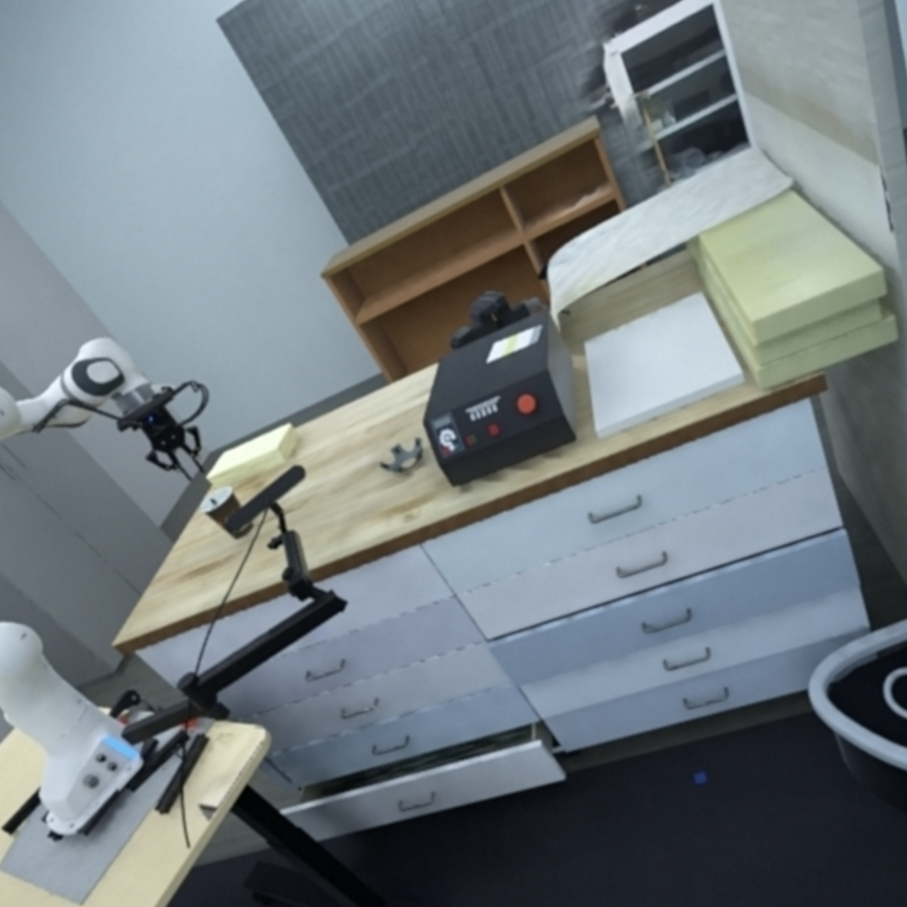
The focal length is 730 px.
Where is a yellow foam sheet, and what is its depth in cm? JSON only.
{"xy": [796, 273], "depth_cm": 120.1}
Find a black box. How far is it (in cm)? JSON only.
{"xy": [530, 371], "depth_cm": 137.0}
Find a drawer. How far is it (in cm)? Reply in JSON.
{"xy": [305, 764], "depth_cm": 191.9}
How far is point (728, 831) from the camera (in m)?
1.637
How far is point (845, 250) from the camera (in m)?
1.187
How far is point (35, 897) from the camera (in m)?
1.339
